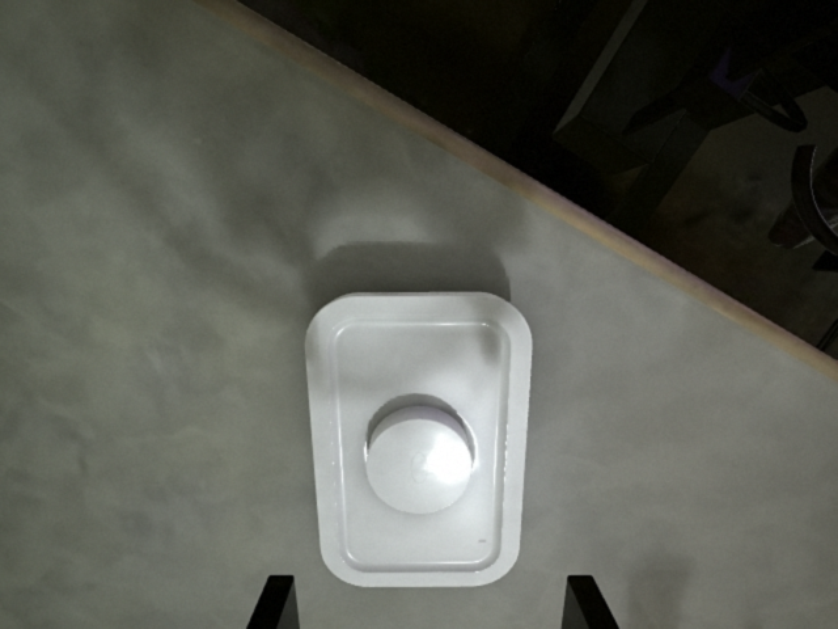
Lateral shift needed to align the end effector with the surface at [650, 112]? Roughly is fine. 18 centimeters to the right
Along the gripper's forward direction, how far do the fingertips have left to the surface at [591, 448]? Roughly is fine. 10 centimeters
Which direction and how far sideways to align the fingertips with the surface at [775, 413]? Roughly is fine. 21 centimeters to the right
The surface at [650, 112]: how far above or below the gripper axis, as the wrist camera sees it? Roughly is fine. 19 centimeters up
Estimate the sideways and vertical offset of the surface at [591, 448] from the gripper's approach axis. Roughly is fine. 10 centimeters to the right, 3 centimeters down
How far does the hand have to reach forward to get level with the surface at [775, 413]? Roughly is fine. 10 centimeters
